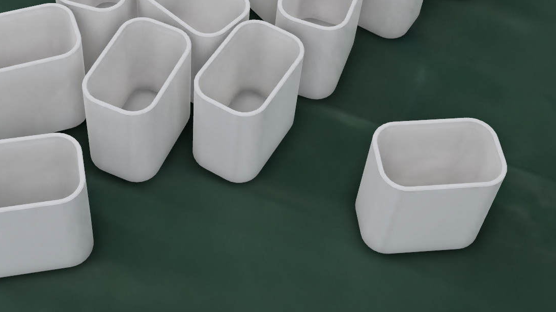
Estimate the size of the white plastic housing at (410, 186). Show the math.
Physical size ≈ 5.0 cm
Edge pixels: (359, 189), (502, 181)
Size in the image = √((502 - 359)² + (189 - 181)²) = 143 px
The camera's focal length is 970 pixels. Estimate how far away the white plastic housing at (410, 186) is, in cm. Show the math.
Distance from the camera = focal length · physical size / size in the image = 970 · 5.0 / 143 = 33.9 cm
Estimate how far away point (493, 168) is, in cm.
32.3
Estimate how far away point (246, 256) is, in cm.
33.8
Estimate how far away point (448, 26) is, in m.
0.411
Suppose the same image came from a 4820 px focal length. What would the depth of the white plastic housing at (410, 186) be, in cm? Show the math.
Distance from the camera = focal length · physical size / size in the image = 4820 · 5.0 / 143 = 168.5 cm
